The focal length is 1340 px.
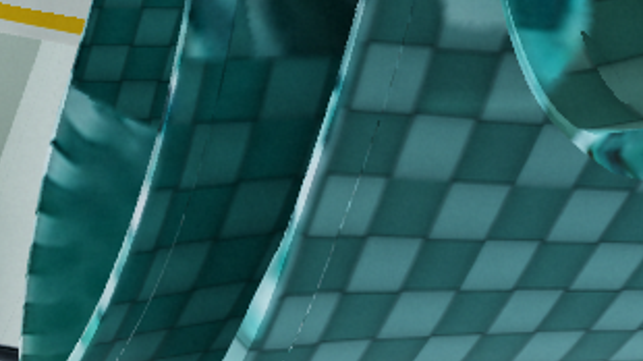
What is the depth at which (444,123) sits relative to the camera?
34.8 cm

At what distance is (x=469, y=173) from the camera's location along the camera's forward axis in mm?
356

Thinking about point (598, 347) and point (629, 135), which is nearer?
point (629, 135)

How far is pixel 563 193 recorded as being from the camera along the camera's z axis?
1.208 feet

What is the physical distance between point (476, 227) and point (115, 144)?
0.243 m

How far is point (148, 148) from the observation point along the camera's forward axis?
573 millimetres

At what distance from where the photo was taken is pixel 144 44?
1.873 ft

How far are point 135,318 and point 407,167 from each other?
0.299 ft

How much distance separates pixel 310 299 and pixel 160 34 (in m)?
0.241

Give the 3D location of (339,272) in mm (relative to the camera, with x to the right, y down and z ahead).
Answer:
(5, 25, 359)

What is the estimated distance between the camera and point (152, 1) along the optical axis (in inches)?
22.20

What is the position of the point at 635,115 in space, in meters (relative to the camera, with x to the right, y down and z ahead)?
(0.054, -0.011, 0.240)

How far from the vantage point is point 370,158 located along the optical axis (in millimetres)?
346

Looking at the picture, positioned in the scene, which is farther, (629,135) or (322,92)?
(322,92)

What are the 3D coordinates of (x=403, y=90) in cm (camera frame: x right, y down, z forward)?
(2.0, -2.3, 34.2)

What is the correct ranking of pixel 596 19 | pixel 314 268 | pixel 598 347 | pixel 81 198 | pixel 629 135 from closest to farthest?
pixel 629 135
pixel 596 19
pixel 314 268
pixel 598 347
pixel 81 198

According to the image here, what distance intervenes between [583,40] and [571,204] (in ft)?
0.377

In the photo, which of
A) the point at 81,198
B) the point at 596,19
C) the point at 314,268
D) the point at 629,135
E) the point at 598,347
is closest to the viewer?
the point at 629,135

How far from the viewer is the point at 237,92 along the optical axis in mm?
358

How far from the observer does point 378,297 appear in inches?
14.54

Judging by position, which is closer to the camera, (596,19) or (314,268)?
(596,19)

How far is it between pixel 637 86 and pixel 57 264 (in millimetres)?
333

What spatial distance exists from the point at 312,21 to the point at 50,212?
223 mm
